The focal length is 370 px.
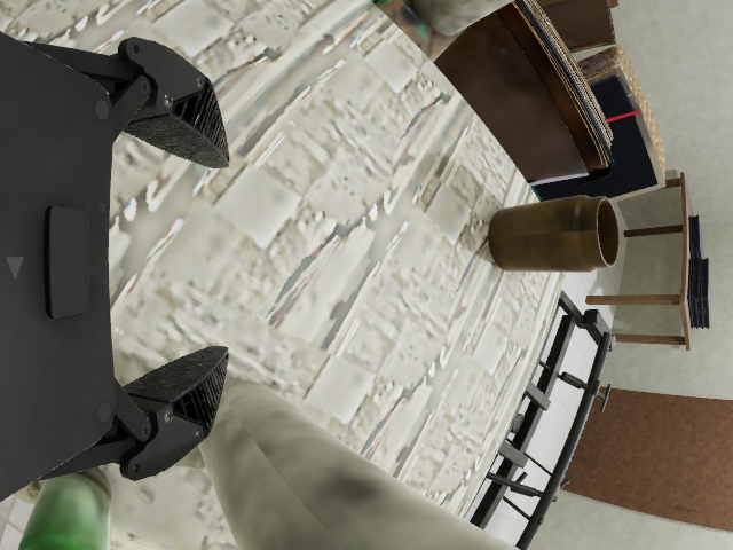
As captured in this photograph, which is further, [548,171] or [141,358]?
[548,171]

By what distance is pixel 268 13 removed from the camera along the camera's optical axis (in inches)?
11.29

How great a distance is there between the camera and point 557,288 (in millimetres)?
543

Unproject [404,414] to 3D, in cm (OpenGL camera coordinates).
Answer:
(4.1, -14.8, -37.2)

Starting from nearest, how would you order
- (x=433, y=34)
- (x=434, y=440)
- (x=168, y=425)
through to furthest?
(x=168, y=425), (x=434, y=440), (x=433, y=34)

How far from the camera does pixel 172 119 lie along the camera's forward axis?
0.110 metres

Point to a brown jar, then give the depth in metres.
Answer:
[542, 245], 0.374 metres

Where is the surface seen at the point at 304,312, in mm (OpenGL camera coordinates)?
(-54, -32, -312)

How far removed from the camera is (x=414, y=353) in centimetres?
37.8

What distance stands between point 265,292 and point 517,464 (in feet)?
1.687

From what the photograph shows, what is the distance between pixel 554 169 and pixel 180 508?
36.34 inches

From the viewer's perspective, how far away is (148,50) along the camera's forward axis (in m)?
0.087

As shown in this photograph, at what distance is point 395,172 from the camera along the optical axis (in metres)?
0.366

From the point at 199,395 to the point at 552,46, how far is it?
81.3 cm

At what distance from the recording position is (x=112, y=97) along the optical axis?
8.3cm

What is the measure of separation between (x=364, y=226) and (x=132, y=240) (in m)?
0.206

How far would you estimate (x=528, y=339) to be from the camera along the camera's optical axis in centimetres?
49.6

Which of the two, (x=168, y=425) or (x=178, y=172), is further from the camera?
(x=178, y=172)
